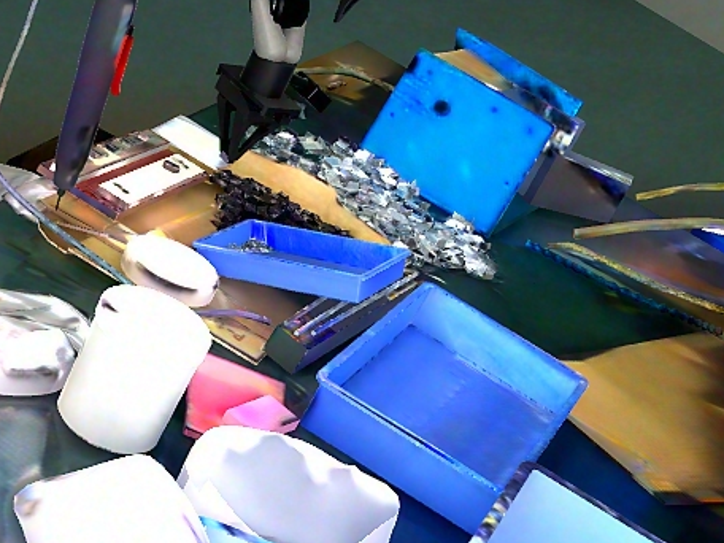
[request] Report the point-to-point distance between pixel column 670, row 313 and the large blue tray seen at column 470, row 399.
[reply] 0.66 m
[request] Report the point-to-point distance between the box seen at column 516, row 161 and the blue bin seen at column 335, row 267.
[reply] 0.53 m
[request] Report the point-to-point distance between pixel column 177, row 240 and pixel column 108, row 350.
[reply] 0.50 m
[request] Report the point-to-point distance between pixel column 111, row 42 and pixel column 535, row 207.
[reply] 1.11 m
[request] Report the point-to-point distance between pixel column 178, row 359 and pixel column 394, row 502.
[reply] 0.24 m
